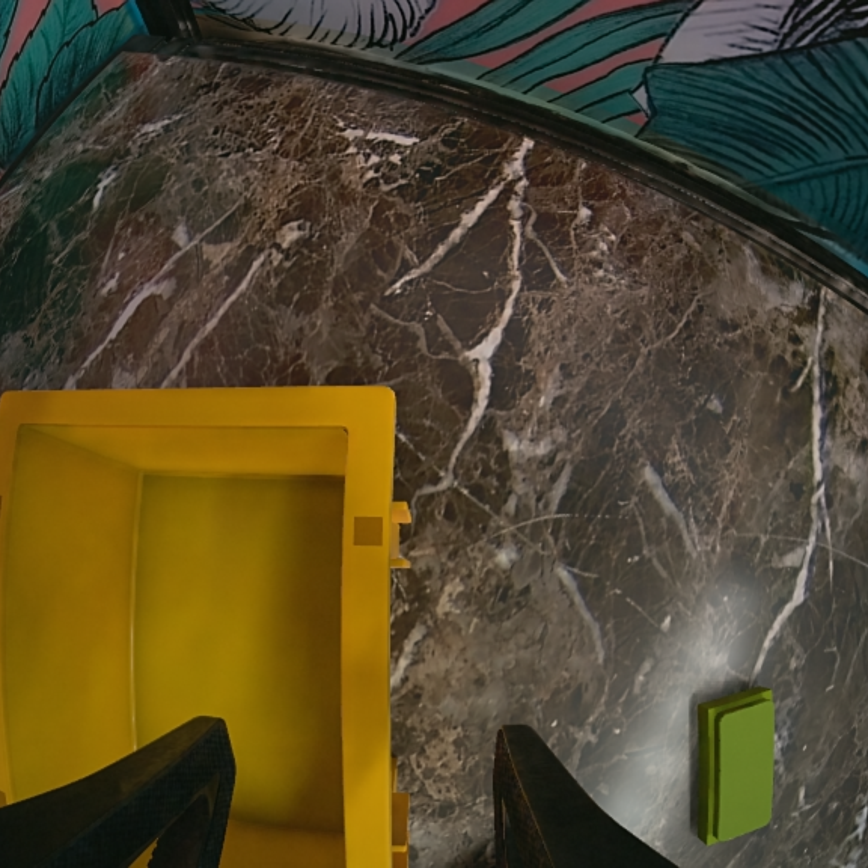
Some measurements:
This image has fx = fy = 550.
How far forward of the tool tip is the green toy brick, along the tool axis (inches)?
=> 2.0 inches
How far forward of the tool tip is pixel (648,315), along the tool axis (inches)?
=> 6.2 inches
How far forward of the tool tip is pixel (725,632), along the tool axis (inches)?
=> 3.8 inches
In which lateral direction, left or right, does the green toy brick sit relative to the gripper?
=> right
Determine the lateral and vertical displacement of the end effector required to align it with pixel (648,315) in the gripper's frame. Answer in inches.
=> right: 4.4 inches, then up: 3.0 inches
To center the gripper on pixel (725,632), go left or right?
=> right
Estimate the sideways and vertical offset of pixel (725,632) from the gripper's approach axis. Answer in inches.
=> right: 5.3 inches, then down: 1.8 inches
